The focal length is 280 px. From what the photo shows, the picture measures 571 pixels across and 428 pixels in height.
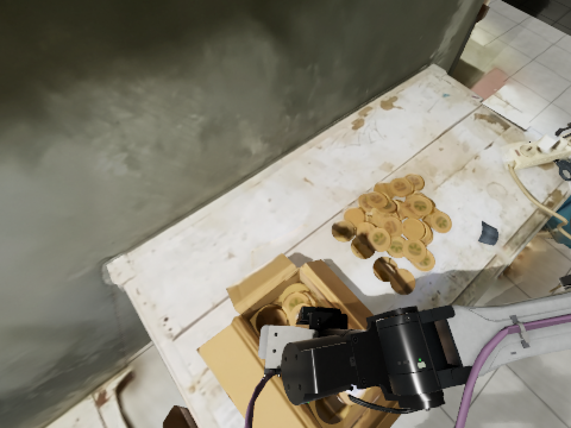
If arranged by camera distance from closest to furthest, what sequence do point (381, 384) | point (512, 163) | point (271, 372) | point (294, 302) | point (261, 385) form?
point (381, 384) → point (261, 385) → point (271, 372) → point (294, 302) → point (512, 163)

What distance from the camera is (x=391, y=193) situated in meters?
0.637

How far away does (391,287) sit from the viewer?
54.2cm

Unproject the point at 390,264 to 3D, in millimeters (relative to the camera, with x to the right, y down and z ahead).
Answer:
(228, 109, 565)

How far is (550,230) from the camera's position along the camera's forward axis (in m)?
1.017

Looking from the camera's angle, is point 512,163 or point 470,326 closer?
point 470,326

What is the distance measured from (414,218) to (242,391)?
473 millimetres

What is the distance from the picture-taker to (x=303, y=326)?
48.5cm

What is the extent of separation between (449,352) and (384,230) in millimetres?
360

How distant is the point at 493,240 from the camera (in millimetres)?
567

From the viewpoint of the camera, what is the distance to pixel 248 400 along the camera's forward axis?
439 millimetres

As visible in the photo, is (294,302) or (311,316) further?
(294,302)

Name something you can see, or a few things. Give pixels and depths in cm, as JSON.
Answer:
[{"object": "white power strip", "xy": [524, 151], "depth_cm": 65.3}]

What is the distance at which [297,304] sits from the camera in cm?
50.8

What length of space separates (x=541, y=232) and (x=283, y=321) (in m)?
1.256

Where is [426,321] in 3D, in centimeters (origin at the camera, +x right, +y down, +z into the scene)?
(13.5, 10.3, 24.6)

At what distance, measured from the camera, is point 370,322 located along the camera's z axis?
296 mm

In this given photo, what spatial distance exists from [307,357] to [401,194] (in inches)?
19.15
